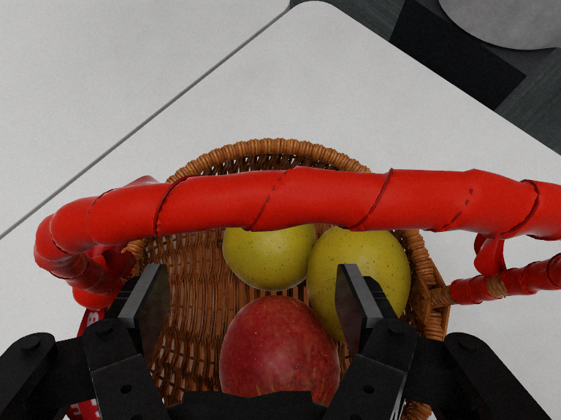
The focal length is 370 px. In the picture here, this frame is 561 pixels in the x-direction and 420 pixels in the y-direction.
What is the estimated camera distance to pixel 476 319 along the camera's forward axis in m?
0.27

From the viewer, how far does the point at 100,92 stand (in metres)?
0.33

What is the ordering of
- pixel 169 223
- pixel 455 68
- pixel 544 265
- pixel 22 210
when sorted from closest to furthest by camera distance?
pixel 169 223 → pixel 544 265 → pixel 22 210 → pixel 455 68

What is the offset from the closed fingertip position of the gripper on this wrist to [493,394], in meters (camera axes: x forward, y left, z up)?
(-0.064, -0.062, -0.014)

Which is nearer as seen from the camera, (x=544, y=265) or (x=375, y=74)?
(x=544, y=265)

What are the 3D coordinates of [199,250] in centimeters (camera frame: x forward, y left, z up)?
(25.4, 5.7, -2.8)

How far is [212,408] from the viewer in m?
0.09

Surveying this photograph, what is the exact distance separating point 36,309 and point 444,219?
0.29 m

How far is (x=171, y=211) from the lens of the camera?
0.204ft

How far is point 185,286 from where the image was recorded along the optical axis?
0.781ft

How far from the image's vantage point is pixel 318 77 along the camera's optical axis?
1.127ft

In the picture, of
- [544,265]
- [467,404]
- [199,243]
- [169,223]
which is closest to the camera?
[169,223]

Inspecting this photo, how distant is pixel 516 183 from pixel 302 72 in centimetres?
30.6

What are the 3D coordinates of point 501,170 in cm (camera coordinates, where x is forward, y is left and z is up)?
(31.6, -18.0, 3.2)

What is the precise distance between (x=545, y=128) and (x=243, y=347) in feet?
4.56

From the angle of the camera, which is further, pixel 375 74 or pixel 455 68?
pixel 455 68

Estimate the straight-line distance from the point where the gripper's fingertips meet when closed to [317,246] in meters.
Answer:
0.07

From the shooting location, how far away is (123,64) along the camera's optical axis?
34.1cm

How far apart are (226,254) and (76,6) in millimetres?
319

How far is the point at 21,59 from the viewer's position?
340 millimetres

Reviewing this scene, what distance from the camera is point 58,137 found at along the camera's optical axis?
12.25 inches

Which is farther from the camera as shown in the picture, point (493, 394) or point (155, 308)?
point (155, 308)

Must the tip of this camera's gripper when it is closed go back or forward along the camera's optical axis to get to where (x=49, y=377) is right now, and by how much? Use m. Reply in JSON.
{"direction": "back", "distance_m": 0.057}

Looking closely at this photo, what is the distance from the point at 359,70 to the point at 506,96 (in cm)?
15.6

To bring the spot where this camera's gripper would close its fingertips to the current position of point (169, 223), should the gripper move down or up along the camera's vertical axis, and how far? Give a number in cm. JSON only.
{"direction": "up", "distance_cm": 2.8}

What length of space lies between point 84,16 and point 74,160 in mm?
164

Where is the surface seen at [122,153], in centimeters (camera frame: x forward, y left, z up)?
(30.8, 13.4, 4.8)
